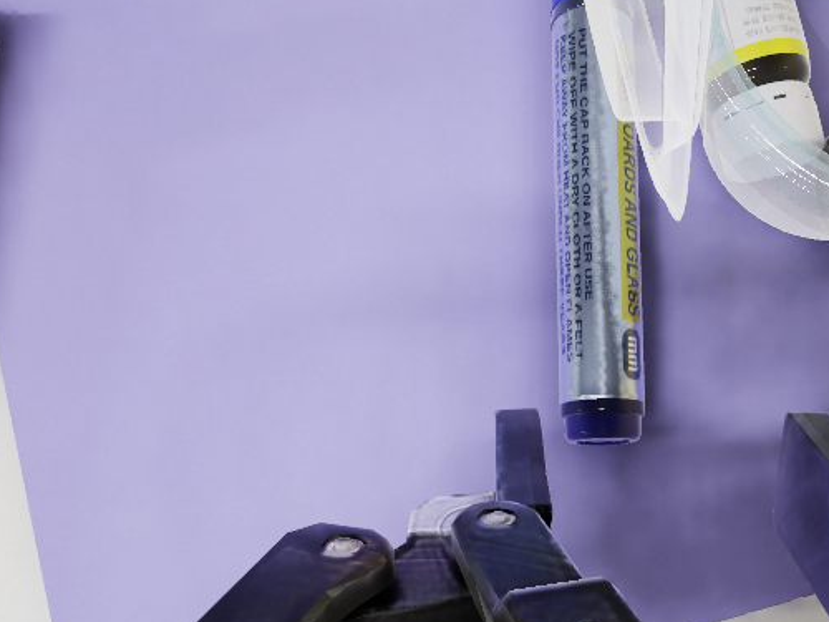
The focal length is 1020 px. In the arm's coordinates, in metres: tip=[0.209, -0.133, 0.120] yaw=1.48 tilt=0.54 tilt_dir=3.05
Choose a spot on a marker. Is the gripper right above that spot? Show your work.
Marker: at (599, 252)
Spot straight below the gripper: (619, 482)
Offset right in the picture ≈ -0.006 m
Offset up in the picture ≈ 0.045 m
Picture right, in the arm's axes = (cos(yaw), sin(yaw)) = (cos(1.48), sin(1.48)) = (0.091, 0.996)
Picture up, in the arm's axes = (-sin(yaw), cos(yaw)) = (-0.996, 0.091)
Move = offset right × picture right + offset up × picture up = -0.006 × (0.091, 0.996) + 0.045 × (-0.996, 0.091) = (-0.045, -0.002) m
New position = tip + move = (0.209, -0.133) + (-0.045, -0.002) = (0.164, -0.135) m
Distance to move = √((-0.045)² + (-0.002)²) = 0.045 m
Lined up (within 0.02 m)? 0.045 ≥ 0.02, so no
